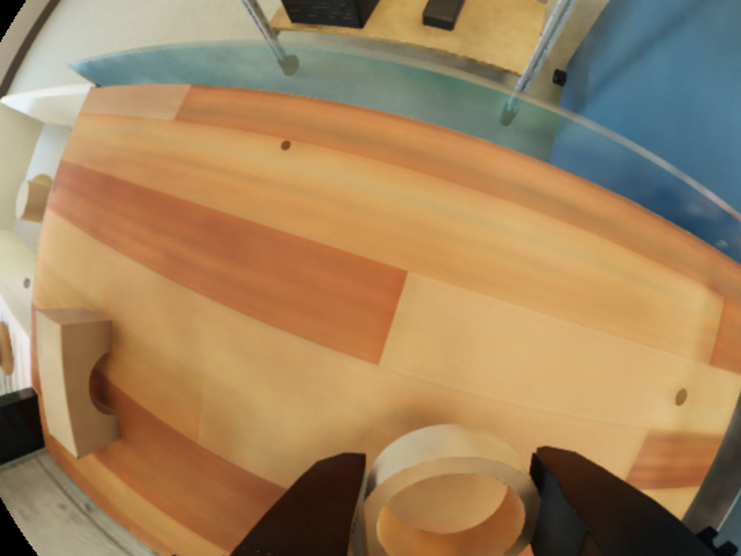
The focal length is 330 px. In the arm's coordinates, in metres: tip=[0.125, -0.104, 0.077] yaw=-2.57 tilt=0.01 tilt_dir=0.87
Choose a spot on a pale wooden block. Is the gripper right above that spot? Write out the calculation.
Pale wooden block: at (92, 430)
Where the gripper would land: (440, 448)
Gap right in the image ≈ -0.146 m
Gap up in the image ≈ -0.012 m, after correcting for the viewing angle (in raw pixels, the point is above the landing spot)
Image right, in the arm's axes = (cos(yaw), sin(yaw)) = (cos(-2.57), sin(-2.57)) = (-0.841, -0.541)
Image up, in the arm's axes = (-sin(yaw), cos(yaw)) = (0.541, -0.841)
Move = gap right × image right + gap up × image up = -0.146 × (-0.841, -0.541) + (-0.012) × (0.541, -0.841) = (0.116, 0.089) m
New position = tip + move = (0.125, -0.104) + (0.116, 0.089) = (0.241, -0.015) m
Distance to move = √(0.116² + 0.089²) = 0.146 m
Lined up (within 0.02 m)? 0.146 ≥ 0.02, so no
